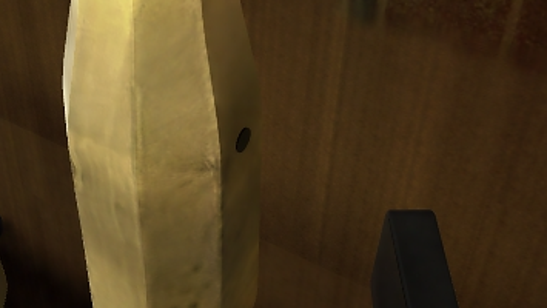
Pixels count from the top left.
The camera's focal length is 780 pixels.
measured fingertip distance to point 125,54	3 centimetres
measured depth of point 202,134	13 centimetres
